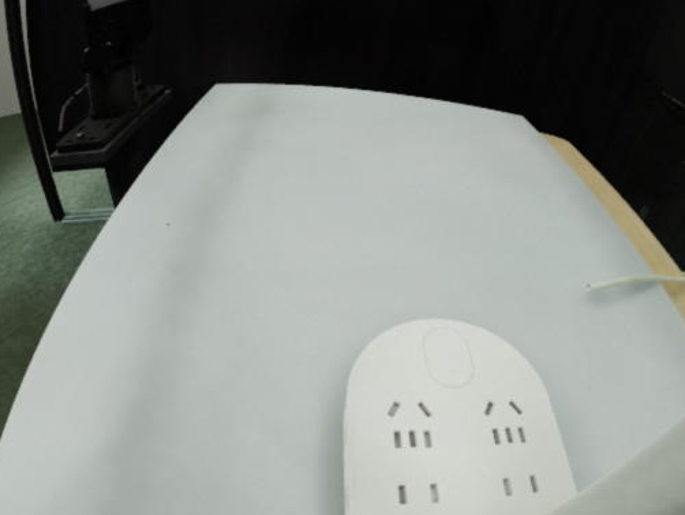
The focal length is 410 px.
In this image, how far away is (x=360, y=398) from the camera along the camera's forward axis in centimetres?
16.2

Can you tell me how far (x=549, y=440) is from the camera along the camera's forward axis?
147 mm

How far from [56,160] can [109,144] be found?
70 mm

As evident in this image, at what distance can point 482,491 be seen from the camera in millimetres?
131

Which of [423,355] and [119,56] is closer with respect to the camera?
[423,355]

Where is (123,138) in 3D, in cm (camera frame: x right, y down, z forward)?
(-25.8, -14.3, 41.9)

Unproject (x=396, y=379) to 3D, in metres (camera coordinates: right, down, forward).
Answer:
(0.023, 0.053, 0.171)

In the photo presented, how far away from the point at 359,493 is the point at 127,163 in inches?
19.74

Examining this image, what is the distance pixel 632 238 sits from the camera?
1.284ft

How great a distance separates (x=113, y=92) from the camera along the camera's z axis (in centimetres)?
41.1

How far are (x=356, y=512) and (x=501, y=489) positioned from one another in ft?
0.190

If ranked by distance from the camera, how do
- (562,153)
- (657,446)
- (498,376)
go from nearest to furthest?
(657,446) < (498,376) < (562,153)

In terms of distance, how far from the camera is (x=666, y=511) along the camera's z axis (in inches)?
1.38

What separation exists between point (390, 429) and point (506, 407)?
0.180 feet

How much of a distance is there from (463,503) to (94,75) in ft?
1.742

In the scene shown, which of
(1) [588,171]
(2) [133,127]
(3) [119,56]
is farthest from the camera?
(1) [588,171]

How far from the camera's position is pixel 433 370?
0.175 meters

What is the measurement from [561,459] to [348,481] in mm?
92

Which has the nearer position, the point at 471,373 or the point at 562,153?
the point at 471,373

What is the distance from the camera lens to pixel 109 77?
0.398m

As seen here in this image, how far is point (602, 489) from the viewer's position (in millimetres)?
52

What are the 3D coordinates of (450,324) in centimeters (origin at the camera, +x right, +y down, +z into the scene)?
(5.5, 3.4, 19.8)

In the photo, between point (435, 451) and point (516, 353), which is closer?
point (435, 451)
